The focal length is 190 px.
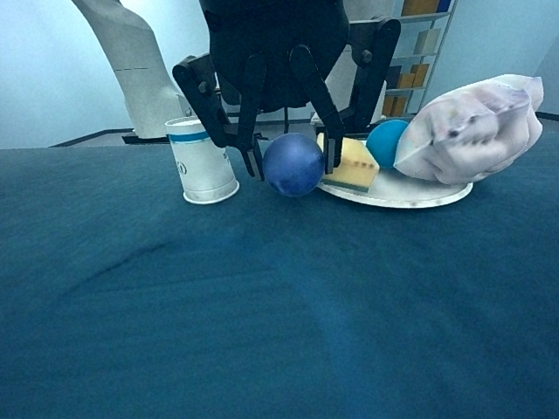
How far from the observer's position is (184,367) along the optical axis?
101mm

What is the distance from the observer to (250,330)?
113 millimetres

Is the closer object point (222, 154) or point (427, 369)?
point (427, 369)

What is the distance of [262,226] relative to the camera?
190 millimetres

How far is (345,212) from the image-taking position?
0.657 feet

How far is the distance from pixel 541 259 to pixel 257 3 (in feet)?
0.816

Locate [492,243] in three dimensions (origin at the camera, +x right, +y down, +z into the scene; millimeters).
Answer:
(177, 28, 155)

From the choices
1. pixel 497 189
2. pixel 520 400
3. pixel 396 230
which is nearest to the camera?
pixel 520 400

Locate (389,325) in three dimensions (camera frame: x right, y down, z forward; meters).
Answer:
(0.065, 0.069, 0.111)

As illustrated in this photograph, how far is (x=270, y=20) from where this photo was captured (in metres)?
0.100

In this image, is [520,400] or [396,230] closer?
[520,400]

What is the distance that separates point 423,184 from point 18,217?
0.503m

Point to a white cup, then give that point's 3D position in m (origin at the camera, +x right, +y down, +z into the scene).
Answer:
(199,182), at (-0.092, -0.032, 0.216)

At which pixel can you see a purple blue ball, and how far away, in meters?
[292, 153], 0.158 meters

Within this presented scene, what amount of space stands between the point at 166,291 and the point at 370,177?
0.718 feet

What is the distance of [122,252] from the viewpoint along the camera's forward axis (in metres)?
0.173

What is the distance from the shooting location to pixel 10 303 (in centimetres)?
13.8

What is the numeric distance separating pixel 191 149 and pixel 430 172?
10.31 inches

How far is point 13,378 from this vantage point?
102 millimetres
